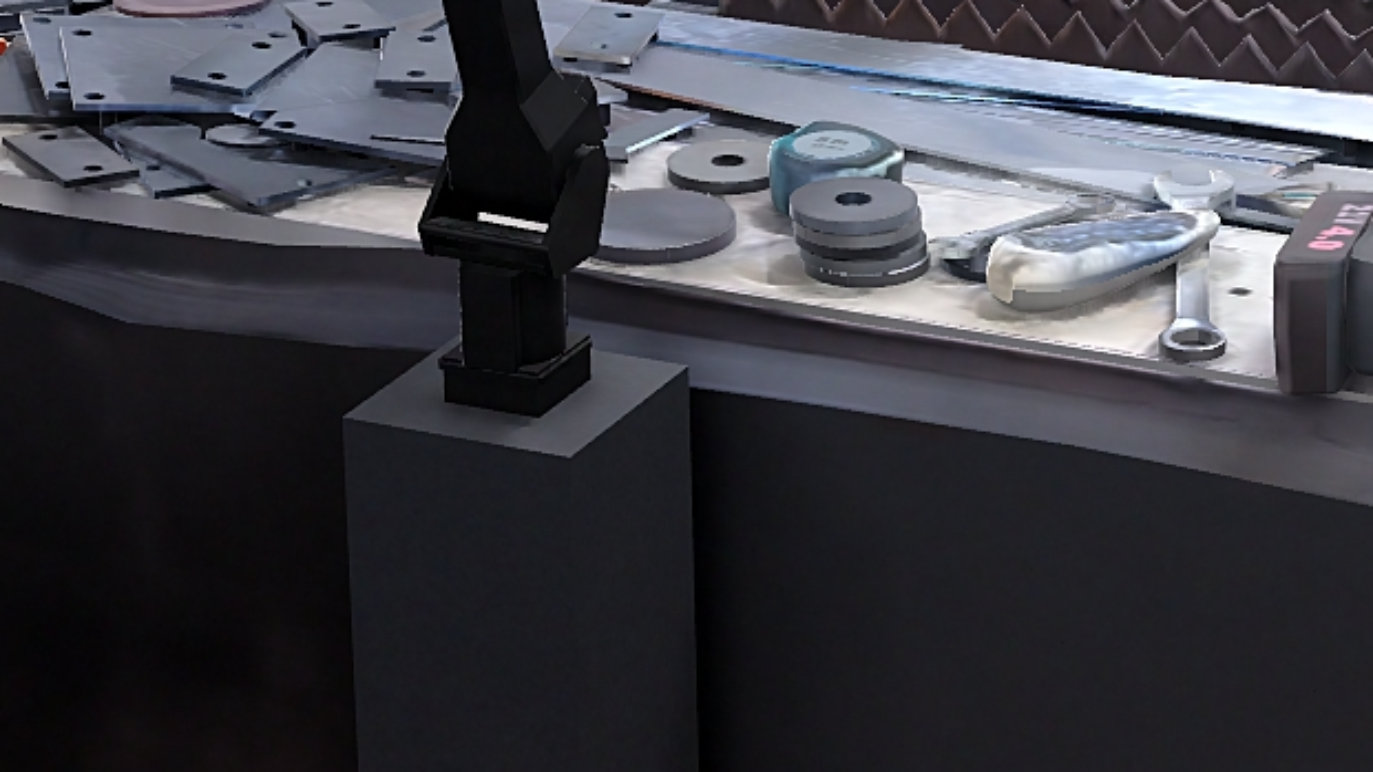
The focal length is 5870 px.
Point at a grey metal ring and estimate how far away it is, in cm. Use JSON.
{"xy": [819, 204], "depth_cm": 337.4}
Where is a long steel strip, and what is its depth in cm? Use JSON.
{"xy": [1329, 113], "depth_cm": 364.5}
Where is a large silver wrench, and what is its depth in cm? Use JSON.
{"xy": [1195, 304], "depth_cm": 330.1}
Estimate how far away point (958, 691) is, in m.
3.298
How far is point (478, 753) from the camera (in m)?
3.217
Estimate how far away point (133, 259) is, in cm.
351.5
